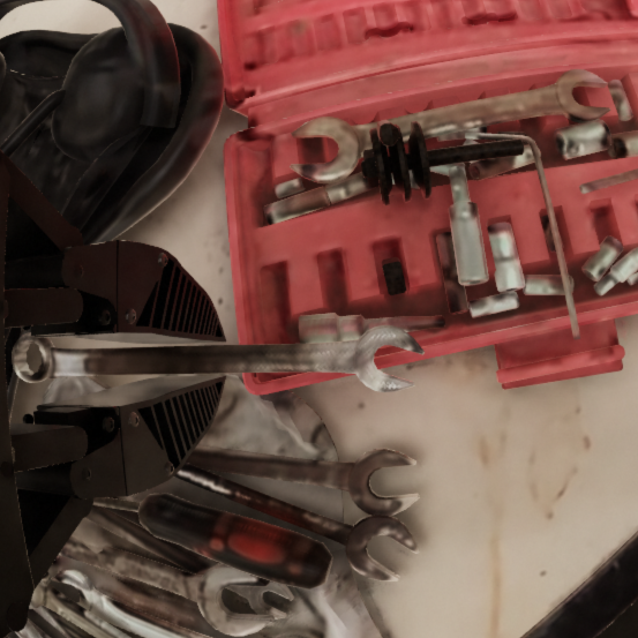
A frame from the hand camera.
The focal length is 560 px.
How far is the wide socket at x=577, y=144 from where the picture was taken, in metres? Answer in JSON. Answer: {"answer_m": 0.220}
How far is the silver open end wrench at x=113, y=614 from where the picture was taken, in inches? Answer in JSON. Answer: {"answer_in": 9.1}
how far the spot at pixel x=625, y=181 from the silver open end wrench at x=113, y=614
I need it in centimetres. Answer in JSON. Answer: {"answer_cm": 30.8}
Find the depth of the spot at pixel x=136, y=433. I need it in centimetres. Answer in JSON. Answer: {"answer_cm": 13.4}
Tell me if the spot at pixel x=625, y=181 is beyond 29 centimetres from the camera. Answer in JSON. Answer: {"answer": false}
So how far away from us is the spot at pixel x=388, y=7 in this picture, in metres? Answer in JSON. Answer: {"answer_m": 0.250}
